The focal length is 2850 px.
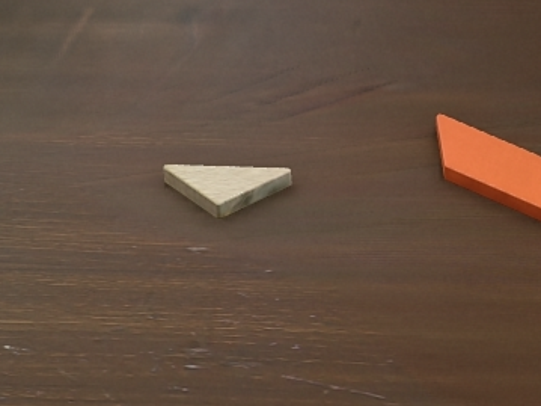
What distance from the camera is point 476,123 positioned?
4.655 feet

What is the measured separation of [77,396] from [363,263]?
0.158m

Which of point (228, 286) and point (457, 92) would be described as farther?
point (457, 92)

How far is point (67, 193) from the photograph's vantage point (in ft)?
4.536

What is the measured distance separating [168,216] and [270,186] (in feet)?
0.169

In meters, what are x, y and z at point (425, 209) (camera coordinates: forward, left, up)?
(1.356, -0.074, -0.003)

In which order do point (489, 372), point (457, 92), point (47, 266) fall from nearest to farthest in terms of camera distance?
point (489, 372) → point (47, 266) → point (457, 92)

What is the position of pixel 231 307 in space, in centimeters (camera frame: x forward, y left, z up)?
(129.7, 1.8, -4.7)

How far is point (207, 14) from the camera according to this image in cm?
152.4

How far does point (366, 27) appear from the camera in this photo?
1503 millimetres

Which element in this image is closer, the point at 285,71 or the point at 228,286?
the point at 228,286

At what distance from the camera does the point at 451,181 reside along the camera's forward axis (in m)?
1.374

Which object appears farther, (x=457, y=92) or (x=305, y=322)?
(x=457, y=92)

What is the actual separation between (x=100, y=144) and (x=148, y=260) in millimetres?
108

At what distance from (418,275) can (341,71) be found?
189 mm

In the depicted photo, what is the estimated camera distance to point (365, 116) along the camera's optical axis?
4.687 feet

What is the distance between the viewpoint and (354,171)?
1.387 meters

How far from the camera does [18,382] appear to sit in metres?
1.256

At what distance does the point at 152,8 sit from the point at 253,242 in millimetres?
234

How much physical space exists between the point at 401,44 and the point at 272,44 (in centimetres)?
6.8

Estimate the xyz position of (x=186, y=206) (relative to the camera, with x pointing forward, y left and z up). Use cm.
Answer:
(136.9, 4.0, -0.1)

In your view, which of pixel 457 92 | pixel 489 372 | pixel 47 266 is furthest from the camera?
pixel 457 92

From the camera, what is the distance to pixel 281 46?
1492mm
